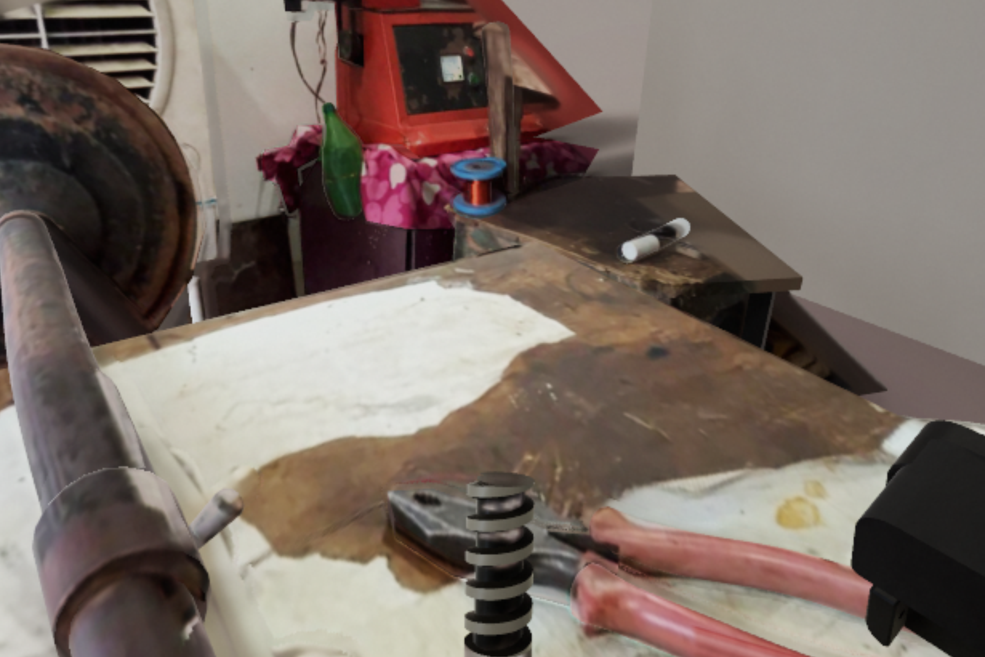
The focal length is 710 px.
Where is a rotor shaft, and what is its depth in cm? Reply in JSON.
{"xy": [495, 652], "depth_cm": 8.5}
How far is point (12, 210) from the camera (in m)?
0.745
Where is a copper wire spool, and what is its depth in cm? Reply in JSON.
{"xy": [478, 197], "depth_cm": 183.7}
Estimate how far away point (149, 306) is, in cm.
91.5
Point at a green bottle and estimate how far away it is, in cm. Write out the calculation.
Location: (346, 170)
Opposite edges: (342, 118), (342, 219)
Size in the image = 219 - 118 = 101 px
Physical size ~ 26.8 cm
Depth = focal length * physical size / size in the image = 710 * 26.8 / 101 = 188.4 cm
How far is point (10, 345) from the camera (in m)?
0.406
